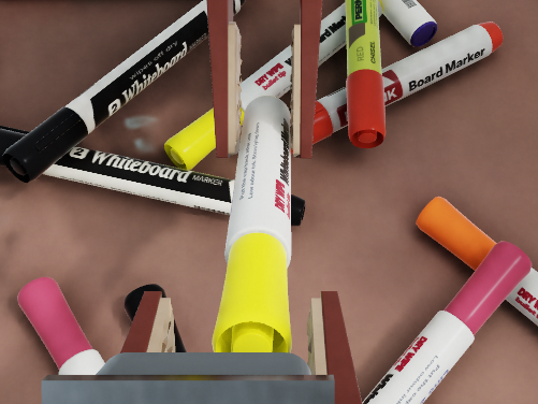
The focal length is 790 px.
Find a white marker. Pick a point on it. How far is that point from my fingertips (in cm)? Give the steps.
Where the fingertips would meet: at (242, 340), depth ~ 16.8 cm
White marker: at (431, 352), depth ~ 28.1 cm
Forward = object depth - fingertip depth = 28.1 - 16.8 = 11.3 cm
Right of the fingertips ~ 6.1 cm
Down from the fingertips ~ 2.8 cm
Distance = sqrt(forward**2 + right**2 + down**2) = sqrt(11.3**2 + 6.1**2 + 2.8**2) = 13.1 cm
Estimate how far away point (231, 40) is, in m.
0.236
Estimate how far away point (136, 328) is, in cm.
15.2
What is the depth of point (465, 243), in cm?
31.6
